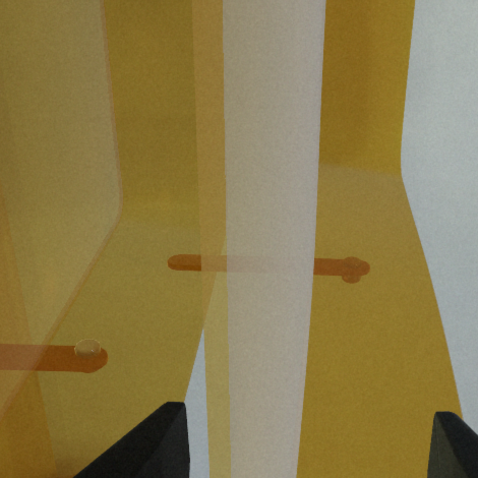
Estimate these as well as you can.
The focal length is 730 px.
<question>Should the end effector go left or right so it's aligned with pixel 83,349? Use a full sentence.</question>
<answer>To line up with pixel 83,349, the gripper must shift left.</answer>
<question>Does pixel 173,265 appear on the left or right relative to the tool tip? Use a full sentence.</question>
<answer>Pixel 173,265 lies to the gripper's left.</answer>
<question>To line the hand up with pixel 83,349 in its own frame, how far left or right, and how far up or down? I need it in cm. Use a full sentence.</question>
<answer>The in-plane displacement from the gripper axis to pixel 83,349 amounts to 7.8 cm to the left and 6.5 cm down.</answer>
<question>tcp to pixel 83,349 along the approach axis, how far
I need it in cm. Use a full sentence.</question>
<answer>In the gripper's forward direction, the gap from the tips to pixel 83,349 measures 11.2 cm.</answer>
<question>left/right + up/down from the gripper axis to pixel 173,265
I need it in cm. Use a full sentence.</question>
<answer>The sideways and vertical offset from the gripper's axis to pixel 173,265 is 6.2 cm to the left and 7.0 cm down.</answer>
